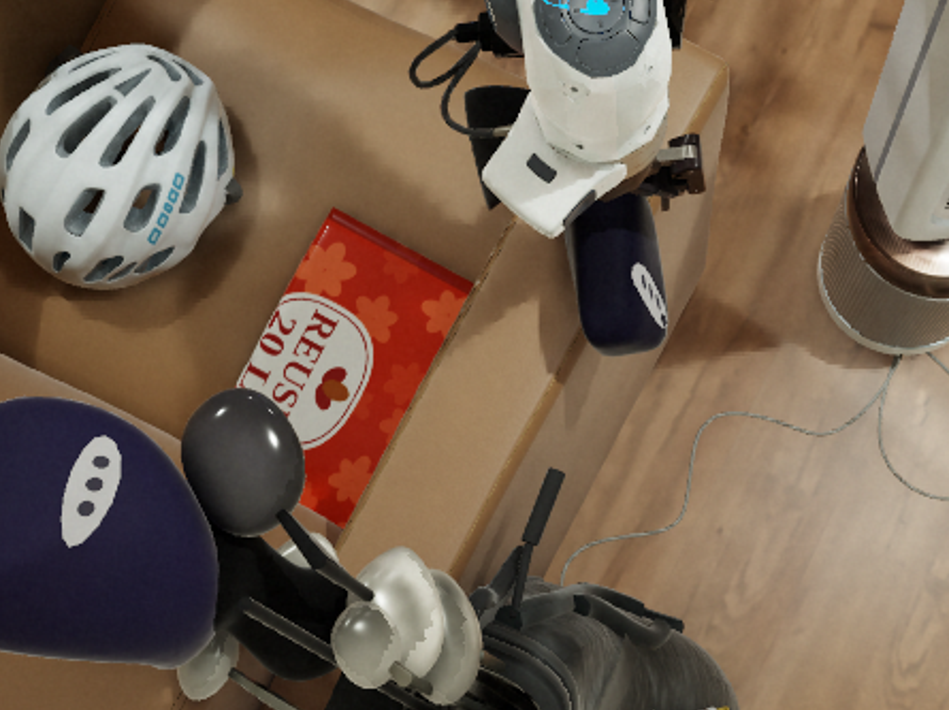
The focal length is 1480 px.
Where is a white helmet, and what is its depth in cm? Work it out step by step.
Position in the image: (105, 82)
Edge pixels: (27, 253), (200, 72)
Size in the image = sqrt((200 - 27)^2 + (253 - 72)^2) = 250 px
Real size: about 24.3 cm
Distance = focal length * real size / size in the image = 1480 * 24.3 / 250 = 143.9 cm
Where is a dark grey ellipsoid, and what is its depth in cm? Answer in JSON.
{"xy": [263, 474], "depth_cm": 90.6}
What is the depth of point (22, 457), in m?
0.848
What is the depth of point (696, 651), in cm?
162.2
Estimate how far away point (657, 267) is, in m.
1.196
